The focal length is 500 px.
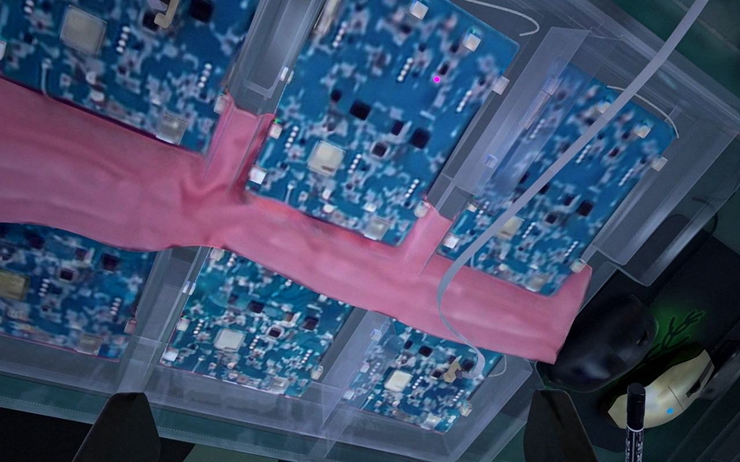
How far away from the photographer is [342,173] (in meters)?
0.30

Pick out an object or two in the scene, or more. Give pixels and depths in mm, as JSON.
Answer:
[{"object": "black marker pen", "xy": [633, 438], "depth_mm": 326}, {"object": "black computer mouse", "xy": [606, 334], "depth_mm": 450}, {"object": "light grey cable", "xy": [659, 57], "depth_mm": 253}, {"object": "pink foam strip", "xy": [97, 172], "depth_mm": 266}]

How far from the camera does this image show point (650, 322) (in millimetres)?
456

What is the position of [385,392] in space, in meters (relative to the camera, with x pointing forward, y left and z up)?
(0.402, -0.013, -0.129)

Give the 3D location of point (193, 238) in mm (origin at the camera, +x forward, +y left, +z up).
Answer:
(287, 101, -4)

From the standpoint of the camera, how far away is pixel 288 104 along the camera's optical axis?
0.28m

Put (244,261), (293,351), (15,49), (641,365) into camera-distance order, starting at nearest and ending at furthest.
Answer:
(15,49), (244,261), (293,351), (641,365)

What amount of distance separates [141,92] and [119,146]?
0.102 feet

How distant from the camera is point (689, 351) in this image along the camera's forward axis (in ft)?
1.66

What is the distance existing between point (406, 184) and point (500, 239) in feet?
0.27

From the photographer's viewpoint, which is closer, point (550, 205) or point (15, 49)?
point (15, 49)

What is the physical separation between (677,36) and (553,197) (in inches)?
4.69

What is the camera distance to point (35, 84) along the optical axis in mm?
250

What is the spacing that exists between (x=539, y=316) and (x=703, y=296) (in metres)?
0.22

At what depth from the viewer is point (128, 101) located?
0.26 meters

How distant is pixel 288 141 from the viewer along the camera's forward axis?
0.939 feet

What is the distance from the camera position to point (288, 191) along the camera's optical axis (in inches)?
11.89

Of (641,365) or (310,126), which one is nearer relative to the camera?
(310,126)
